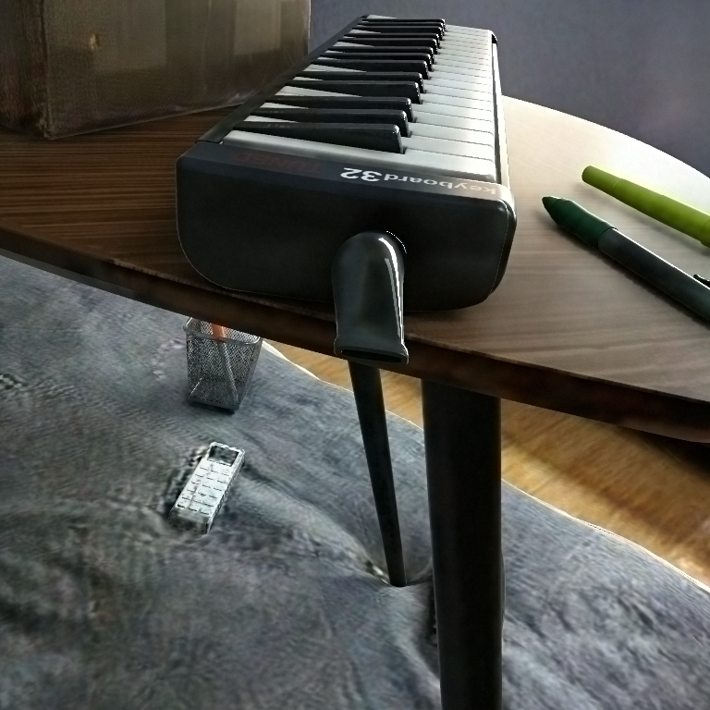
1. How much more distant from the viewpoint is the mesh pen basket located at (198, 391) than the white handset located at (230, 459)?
About 15.9 centimeters further away.
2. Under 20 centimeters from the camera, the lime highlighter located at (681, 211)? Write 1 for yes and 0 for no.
0
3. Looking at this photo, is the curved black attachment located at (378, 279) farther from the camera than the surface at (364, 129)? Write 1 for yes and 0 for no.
0
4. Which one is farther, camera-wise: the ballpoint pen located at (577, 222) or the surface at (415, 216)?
The ballpoint pen located at (577, 222), by depth.
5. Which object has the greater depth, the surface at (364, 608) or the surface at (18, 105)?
The surface at (364, 608) is further.
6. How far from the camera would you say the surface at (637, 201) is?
Its depth is about 35.1 centimeters.
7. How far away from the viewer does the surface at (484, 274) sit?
Roughly 23.4 centimeters from the viewpoint.
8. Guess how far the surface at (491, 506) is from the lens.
It's about 32.5 centimeters away.
